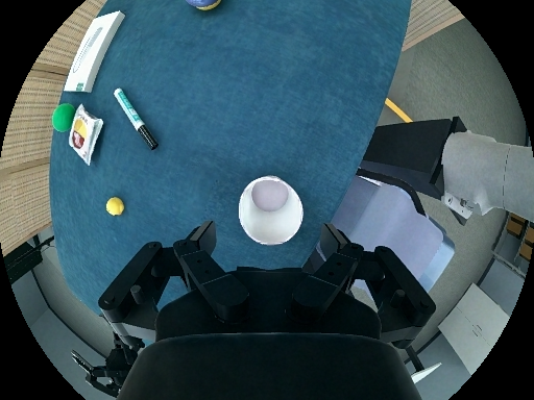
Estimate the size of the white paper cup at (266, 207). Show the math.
Real size ≈ 7.2 cm
Edge pixels: (246, 187), (294, 235)
Apparent size = √((294 - 246)² + (235 - 187)²) = 68 px
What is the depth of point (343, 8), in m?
0.18
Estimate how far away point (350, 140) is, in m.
0.25
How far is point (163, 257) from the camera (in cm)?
9.1
